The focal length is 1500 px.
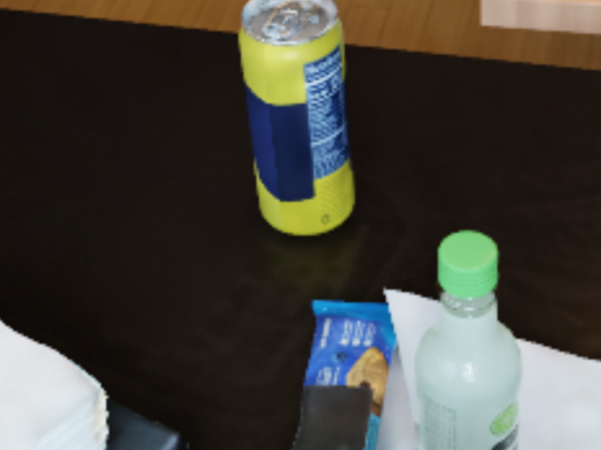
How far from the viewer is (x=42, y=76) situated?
1.041m

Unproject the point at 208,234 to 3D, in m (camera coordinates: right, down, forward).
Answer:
(-0.056, 0.005, 0.910)

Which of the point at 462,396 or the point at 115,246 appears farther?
the point at 115,246

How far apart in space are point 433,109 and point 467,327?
1.129ft

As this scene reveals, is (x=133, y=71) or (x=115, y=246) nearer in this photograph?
(x=115, y=246)

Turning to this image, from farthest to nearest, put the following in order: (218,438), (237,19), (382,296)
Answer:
(237,19) → (382,296) → (218,438)

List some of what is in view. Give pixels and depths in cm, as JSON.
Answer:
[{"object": "snack packet", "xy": [335, 438], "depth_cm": 77.2}]

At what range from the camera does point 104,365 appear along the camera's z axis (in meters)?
0.837

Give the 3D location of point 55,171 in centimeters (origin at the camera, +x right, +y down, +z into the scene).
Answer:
(-15.8, -3.4, 96.3)

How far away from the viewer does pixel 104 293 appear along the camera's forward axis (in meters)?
0.879

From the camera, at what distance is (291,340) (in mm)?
841

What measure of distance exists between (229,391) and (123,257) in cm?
12.9

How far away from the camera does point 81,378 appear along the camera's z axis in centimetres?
71.9

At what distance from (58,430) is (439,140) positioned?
1.177 feet

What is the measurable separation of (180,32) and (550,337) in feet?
1.253

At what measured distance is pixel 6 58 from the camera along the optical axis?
1060 mm

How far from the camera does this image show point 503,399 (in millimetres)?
679

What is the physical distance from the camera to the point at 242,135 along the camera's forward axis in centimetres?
97.6
